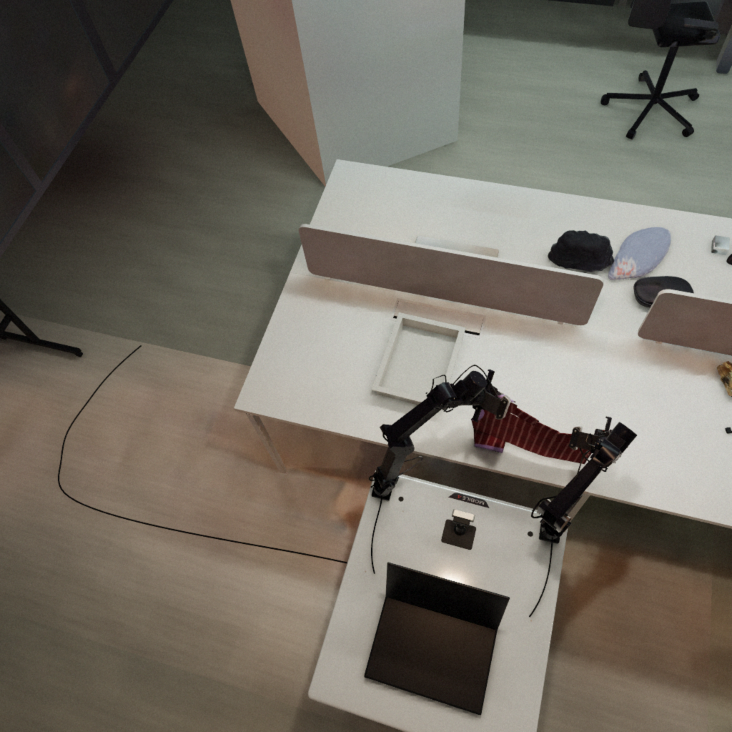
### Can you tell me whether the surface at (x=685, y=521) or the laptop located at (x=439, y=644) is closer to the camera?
the laptop located at (x=439, y=644)

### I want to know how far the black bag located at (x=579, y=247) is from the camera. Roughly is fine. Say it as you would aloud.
nine feet

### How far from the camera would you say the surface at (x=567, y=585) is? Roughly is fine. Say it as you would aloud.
nine feet

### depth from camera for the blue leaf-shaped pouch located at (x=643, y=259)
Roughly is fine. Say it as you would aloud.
nine feet

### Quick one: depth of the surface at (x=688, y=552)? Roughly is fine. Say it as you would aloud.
ten feet

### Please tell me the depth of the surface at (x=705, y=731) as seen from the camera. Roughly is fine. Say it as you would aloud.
eight feet

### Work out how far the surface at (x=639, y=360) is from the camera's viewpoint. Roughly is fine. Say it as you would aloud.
eight feet

